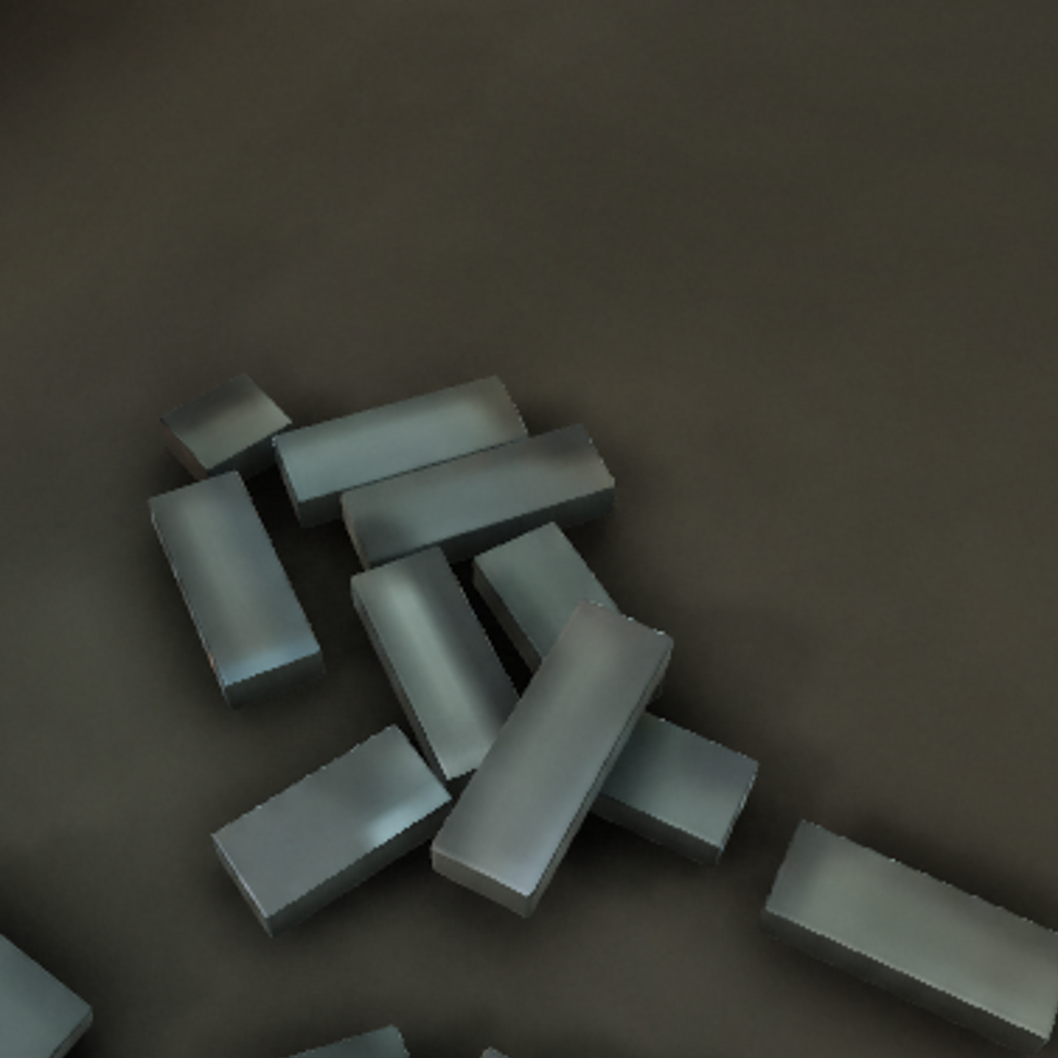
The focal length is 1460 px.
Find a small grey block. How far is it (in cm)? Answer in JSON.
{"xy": [660, 761], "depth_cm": 12.9}
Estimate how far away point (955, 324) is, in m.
0.171
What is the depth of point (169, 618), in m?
0.142
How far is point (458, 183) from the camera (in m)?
0.182
